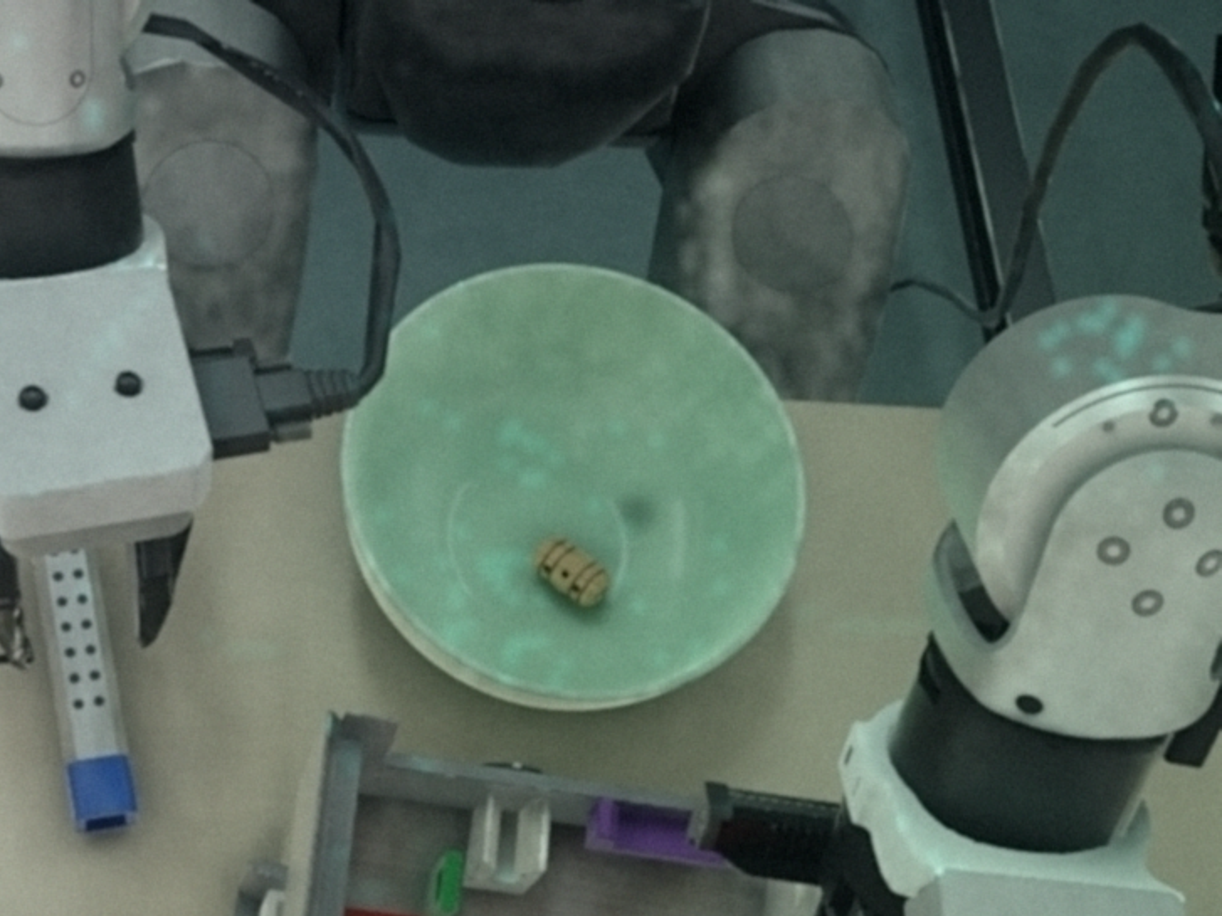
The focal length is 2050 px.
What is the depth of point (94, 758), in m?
0.552
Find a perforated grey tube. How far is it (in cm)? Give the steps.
Pixel: (78, 696)
Opposite edges: (54, 697), (117, 686)
Size in pixels = √((117 - 54)² + (697 - 686)²) = 64 px
Real size ≈ 1.7 cm
Depth = focal length × real size / size in pixels = 2050 × 1.7 / 64 = 54.5 cm
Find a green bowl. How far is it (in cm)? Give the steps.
Pixel: (696, 557)
Opposite edges: (341, 486), (804, 486)
Size in pixels = 804 - 341 = 463 px
Real size ≈ 12.9 cm
Depth = focal length × real size / size in pixels = 2050 × 12.9 / 463 = 57.1 cm
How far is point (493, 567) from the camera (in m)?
0.604
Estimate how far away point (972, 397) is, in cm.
37.7
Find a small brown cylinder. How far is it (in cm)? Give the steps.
Pixel: (575, 573)
Opposite edges: (538, 546), (603, 595)
Size in pixels = √((603 - 538)² + (595 - 546)²) = 81 px
Real size ≈ 2.4 cm
Depth = focal length × real size / size in pixels = 2050 × 2.4 / 81 = 60.7 cm
